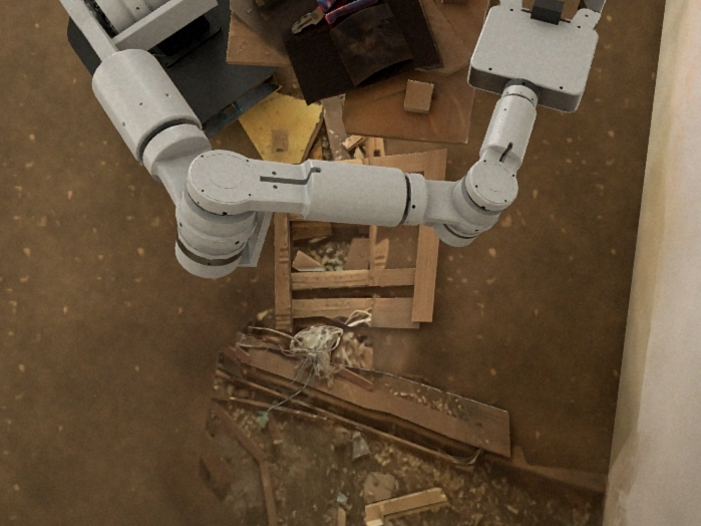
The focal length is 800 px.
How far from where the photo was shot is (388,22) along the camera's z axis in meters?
1.331

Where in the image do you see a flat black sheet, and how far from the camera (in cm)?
[310, 66], 135.5 cm

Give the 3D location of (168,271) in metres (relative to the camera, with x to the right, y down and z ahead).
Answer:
(-0.520, 0.024, 2.325)

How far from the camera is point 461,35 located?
4.455 feet

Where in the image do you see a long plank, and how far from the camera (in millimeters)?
(404, 404), 2199 millimeters

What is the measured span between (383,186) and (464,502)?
58.09 inches

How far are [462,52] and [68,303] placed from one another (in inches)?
58.82

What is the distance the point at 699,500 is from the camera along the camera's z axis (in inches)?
58.26

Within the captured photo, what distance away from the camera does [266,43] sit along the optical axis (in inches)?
53.97

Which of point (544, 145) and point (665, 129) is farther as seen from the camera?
point (544, 145)

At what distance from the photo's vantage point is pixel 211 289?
7.577ft

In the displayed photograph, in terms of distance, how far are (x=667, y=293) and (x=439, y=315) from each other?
2.075 ft

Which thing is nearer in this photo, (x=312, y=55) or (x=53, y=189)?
(x=312, y=55)

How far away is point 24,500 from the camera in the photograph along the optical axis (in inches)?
91.01

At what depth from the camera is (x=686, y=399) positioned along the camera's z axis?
162.7 centimetres

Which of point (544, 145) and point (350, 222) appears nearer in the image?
point (350, 222)

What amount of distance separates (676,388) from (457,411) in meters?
0.647

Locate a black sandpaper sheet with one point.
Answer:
(361,52)

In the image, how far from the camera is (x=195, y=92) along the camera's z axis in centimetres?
209.5

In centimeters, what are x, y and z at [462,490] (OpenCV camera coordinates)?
(31.0, 62.5, 220.3)
